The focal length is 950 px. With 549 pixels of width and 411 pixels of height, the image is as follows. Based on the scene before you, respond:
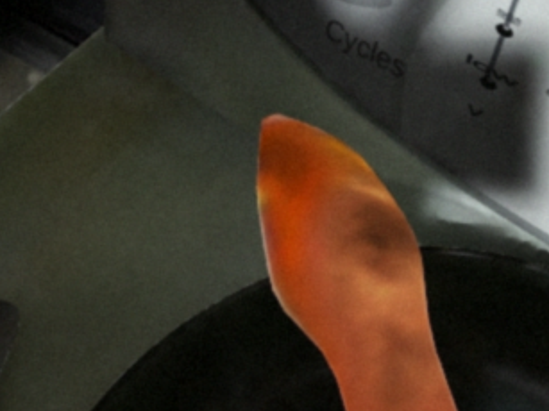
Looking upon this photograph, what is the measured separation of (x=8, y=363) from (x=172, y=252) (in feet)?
0.209

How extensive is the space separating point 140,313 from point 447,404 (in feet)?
0.663

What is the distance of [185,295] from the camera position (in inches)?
13.28

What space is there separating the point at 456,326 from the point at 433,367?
0.155 m

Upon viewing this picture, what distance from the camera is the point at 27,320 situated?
1.117 ft

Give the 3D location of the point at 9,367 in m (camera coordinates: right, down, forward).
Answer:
(-0.085, 0.053, 0.332)

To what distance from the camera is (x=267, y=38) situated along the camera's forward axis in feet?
1.139

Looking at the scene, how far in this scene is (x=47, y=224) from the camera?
36.1 cm

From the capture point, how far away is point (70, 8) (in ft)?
4.732

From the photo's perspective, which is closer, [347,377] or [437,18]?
[347,377]

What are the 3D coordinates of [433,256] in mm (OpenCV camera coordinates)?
(49, 16, 288)

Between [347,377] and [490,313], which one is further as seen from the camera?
[490,313]

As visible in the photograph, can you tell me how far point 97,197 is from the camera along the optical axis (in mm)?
365

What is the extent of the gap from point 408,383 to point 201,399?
6.38 inches

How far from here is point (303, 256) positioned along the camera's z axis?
166mm

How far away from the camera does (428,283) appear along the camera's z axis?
0.296 meters

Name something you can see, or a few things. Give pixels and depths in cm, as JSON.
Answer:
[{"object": "orange utensil", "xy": [362, 288], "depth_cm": 15.8}]
